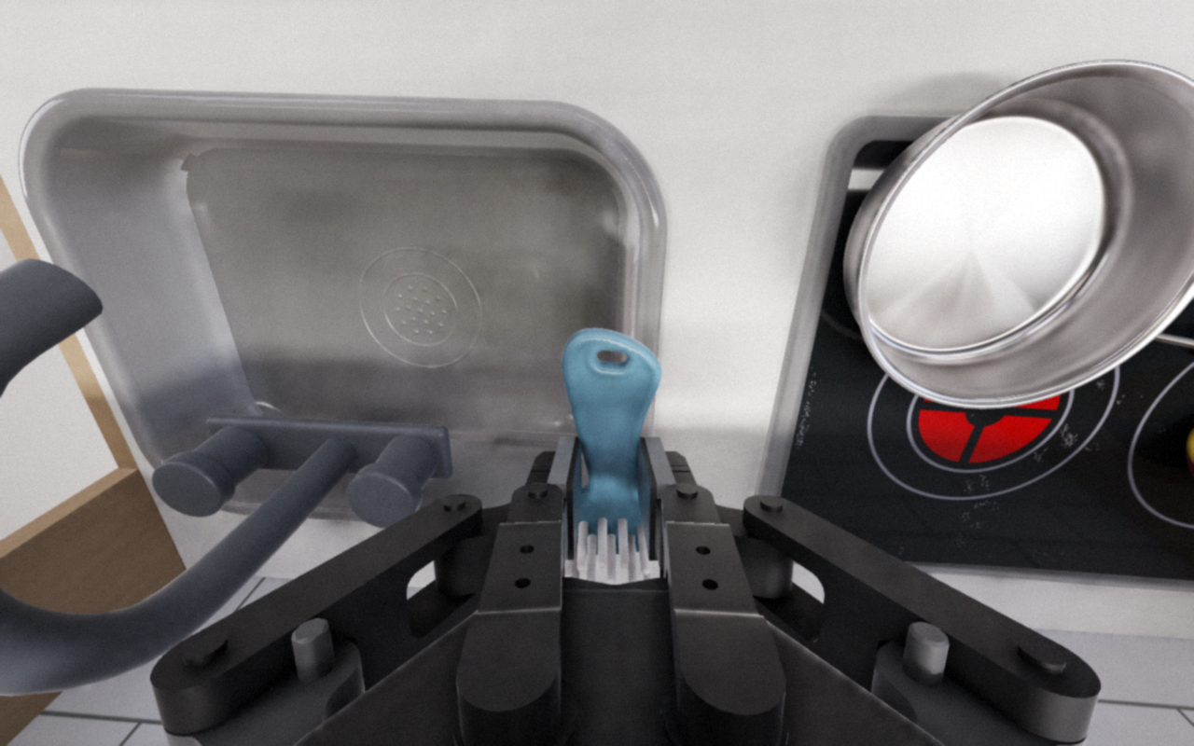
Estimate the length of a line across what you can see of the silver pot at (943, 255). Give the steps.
Physical span ≈ 9.9 cm
Opposite edges: (1018, 81), (1018, 405)
Apparent span = 405 − 81 = 324 px
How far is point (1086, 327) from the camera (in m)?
0.16
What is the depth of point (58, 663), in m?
0.10
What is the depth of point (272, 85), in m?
0.16
